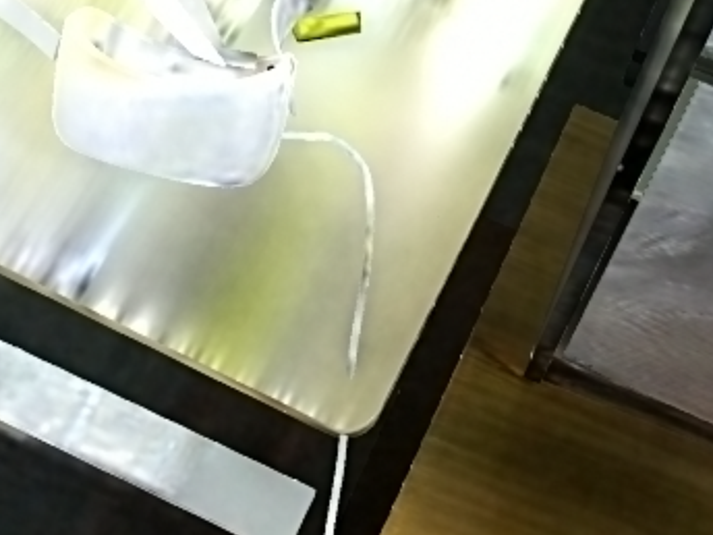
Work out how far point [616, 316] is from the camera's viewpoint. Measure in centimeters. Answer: 135.8 cm
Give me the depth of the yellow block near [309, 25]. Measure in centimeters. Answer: 126.9 cm
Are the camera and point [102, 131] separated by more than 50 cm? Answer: yes
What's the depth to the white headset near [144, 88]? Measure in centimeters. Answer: 113.0 cm
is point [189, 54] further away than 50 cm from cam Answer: yes
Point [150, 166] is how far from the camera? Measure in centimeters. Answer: 115.2 cm
